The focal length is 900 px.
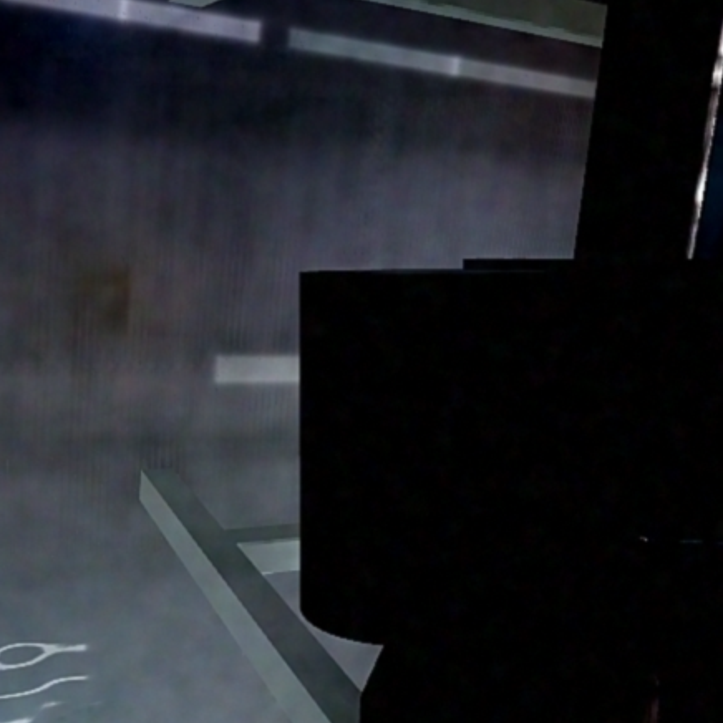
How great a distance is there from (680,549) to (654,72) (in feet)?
0.272

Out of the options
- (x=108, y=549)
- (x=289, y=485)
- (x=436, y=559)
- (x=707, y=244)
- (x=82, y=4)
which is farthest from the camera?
(x=289, y=485)

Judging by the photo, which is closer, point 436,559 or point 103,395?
point 436,559

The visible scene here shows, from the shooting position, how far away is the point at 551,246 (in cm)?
101.8

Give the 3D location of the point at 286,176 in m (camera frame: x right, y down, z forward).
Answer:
(-0.072, -0.177, 0.853)

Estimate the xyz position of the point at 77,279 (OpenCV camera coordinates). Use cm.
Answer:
(-25.1, -7.2, 78.4)

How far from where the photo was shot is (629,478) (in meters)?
0.069

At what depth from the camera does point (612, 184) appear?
0.141 metres

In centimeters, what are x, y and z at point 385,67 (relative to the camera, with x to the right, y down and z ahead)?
(2.3, -28.8, 87.6)

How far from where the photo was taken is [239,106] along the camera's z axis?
2.682 ft

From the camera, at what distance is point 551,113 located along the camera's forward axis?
3.208 feet

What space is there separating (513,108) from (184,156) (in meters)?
0.363

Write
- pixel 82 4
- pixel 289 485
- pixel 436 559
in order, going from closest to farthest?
pixel 436 559
pixel 82 4
pixel 289 485

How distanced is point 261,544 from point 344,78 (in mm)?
446

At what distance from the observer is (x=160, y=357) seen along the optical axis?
0.835m

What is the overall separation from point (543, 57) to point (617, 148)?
0.880m

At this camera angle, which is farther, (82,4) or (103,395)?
(103,395)

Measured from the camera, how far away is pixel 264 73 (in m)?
0.821

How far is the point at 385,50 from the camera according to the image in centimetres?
87.2

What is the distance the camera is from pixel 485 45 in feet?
3.023

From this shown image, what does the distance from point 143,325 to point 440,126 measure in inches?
14.29

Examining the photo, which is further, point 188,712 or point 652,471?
point 188,712

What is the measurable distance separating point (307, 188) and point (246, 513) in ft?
1.092
